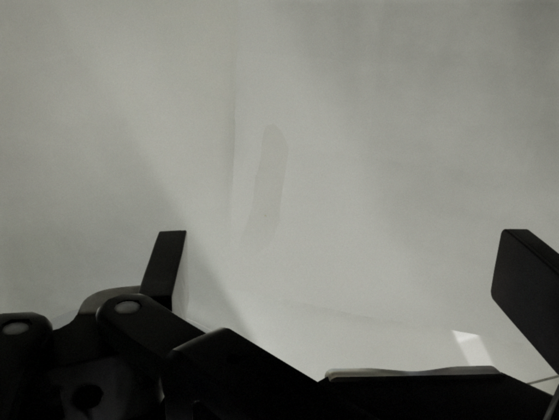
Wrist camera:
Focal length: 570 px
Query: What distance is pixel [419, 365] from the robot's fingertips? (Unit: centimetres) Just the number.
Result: 17.5
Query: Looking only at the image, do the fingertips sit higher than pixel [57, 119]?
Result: no
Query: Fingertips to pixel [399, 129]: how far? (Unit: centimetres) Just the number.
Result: 11.9
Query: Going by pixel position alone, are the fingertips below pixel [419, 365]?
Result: no
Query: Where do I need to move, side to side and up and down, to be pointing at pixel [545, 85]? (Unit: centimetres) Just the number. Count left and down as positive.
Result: -10.6, -3.2
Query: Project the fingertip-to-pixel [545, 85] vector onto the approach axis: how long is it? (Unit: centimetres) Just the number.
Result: 8.7
